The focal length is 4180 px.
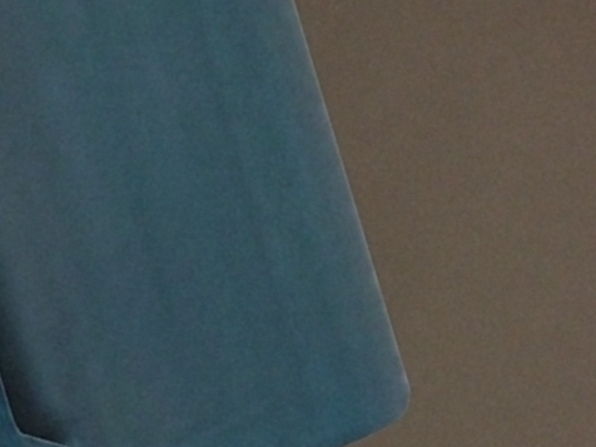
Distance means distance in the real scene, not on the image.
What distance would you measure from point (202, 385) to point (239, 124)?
0.102ft

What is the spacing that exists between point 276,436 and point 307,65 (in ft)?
0.16

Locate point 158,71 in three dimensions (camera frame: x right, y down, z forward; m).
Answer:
(-0.016, -0.017, 0.478)

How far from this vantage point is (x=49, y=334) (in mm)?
473

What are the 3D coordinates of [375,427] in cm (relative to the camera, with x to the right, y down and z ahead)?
(0.9, 2.4, 49.4)

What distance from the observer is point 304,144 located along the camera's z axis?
0.49 meters

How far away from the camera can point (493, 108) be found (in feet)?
2.36

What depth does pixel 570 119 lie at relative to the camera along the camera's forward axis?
718 mm

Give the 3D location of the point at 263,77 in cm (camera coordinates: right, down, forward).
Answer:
(-0.4, -1.7, 49.0)

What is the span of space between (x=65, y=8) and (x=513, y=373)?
0.748 feet

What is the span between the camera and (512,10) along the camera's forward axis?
73.1cm

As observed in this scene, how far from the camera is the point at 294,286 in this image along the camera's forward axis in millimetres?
486

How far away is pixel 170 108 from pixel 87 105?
0.01 metres

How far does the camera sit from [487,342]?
2.268 ft

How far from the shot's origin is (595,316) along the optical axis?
69.4cm

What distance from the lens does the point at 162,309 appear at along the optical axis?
0.47m
